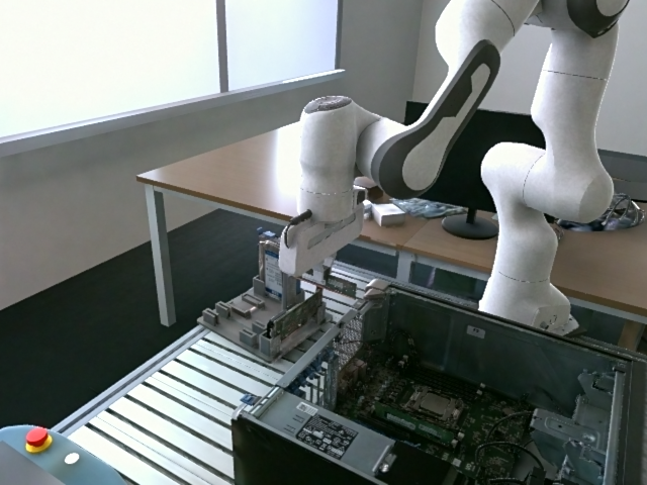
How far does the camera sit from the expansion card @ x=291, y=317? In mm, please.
1044 mm
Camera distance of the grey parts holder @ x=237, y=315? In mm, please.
1146 mm
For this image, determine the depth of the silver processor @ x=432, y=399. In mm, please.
898 mm
